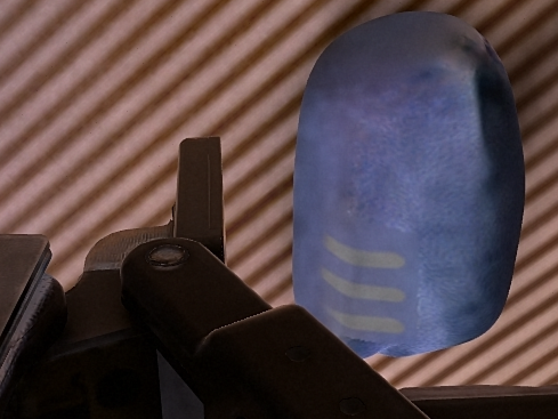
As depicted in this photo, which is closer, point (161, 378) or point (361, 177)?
point (161, 378)

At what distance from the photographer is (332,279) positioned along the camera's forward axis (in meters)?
0.230

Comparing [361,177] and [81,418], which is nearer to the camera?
[81,418]

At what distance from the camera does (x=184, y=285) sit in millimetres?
111

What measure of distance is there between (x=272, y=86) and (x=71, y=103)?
0.173ft

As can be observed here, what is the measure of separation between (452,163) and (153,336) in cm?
11.2

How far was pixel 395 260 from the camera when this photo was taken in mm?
222

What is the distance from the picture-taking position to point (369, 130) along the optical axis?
8.24 inches

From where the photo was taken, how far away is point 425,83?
20.6 centimetres

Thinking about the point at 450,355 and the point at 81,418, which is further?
the point at 450,355

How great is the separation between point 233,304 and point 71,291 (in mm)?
25

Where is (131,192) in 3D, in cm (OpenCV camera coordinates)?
(-4.0, -0.5, 25.9)

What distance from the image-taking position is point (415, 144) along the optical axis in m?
0.209

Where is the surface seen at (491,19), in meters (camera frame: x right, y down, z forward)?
(0.054, -0.048, 0.240)

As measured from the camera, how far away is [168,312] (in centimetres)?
10.7

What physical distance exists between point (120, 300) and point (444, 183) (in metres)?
0.111

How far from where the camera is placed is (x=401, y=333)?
0.233m

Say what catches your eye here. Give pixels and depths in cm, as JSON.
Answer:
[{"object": "blue rolled socks", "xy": [433, 265], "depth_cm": 22.3}]
